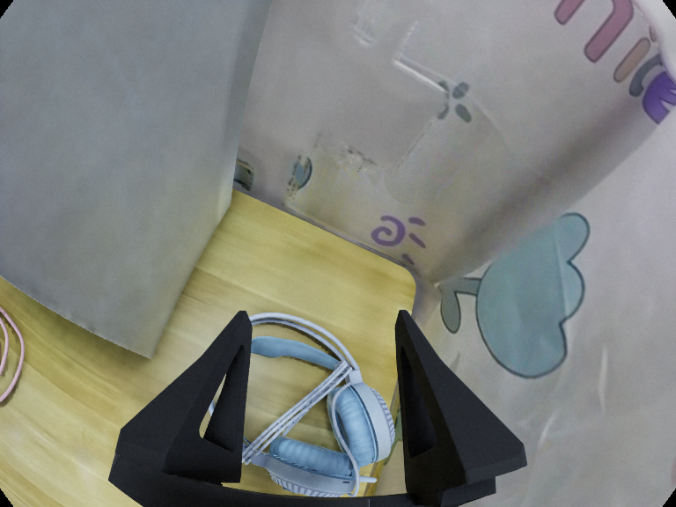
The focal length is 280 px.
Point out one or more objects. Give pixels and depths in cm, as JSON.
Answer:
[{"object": "light blue headphones", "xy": [294, 472], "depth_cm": 20.0}]

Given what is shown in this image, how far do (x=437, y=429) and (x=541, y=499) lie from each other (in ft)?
0.549

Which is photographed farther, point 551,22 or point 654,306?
point 551,22

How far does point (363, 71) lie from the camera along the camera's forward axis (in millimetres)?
226

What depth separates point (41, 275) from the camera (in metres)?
0.073

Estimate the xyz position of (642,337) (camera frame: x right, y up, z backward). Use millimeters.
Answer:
(179, -49, -91)

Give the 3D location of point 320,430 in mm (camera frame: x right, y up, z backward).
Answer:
(-21, -220, -305)

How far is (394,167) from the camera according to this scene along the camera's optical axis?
30.8 cm

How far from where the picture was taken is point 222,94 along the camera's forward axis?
186 mm

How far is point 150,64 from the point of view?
90 millimetres

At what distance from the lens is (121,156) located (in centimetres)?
10.6

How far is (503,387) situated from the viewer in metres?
0.193

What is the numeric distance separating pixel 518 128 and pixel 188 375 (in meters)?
0.291

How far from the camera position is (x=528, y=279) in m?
0.212

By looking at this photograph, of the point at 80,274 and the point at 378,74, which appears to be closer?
the point at 80,274

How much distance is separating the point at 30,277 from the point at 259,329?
285mm

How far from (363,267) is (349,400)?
22.1 cm

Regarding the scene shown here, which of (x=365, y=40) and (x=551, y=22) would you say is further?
(x=365, y=40)
